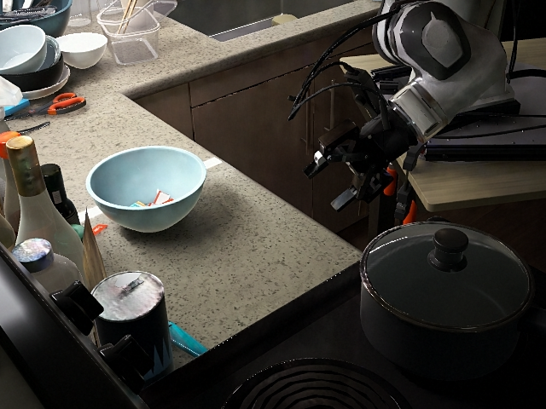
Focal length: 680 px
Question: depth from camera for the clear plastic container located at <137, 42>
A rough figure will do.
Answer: 1.58 m

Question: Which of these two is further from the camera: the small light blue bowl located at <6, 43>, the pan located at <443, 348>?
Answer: the small light blue bowl

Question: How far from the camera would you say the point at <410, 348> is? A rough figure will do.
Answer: 0.72 m

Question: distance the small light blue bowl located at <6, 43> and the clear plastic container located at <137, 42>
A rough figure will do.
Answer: 0.29 m

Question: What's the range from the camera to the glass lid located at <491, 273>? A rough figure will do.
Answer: 0.74 m

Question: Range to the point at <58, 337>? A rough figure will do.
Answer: 0.42 m

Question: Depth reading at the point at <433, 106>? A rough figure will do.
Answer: 1.00 m

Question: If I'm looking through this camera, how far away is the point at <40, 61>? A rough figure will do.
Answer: 1.43 m

